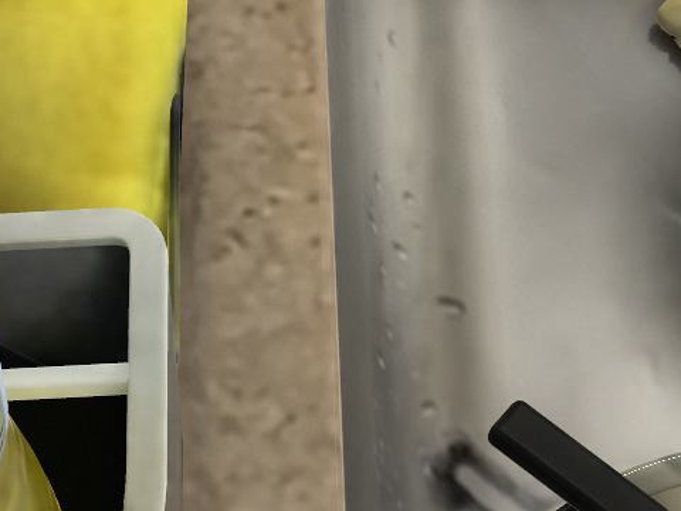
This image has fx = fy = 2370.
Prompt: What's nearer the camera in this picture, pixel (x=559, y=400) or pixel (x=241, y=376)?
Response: Pixel (x=241, y=376) is closer to the camera.

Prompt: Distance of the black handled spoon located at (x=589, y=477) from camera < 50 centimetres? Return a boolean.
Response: false

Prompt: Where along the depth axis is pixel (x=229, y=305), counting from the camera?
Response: The depth is 58.9 centimetres.

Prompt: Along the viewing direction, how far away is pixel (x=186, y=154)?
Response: Depth: 61.5 centimetres.

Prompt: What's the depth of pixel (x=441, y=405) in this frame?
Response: 72.3 centimetres from the camera.

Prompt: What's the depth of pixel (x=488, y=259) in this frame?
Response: The depth is 76.1 centimetres.

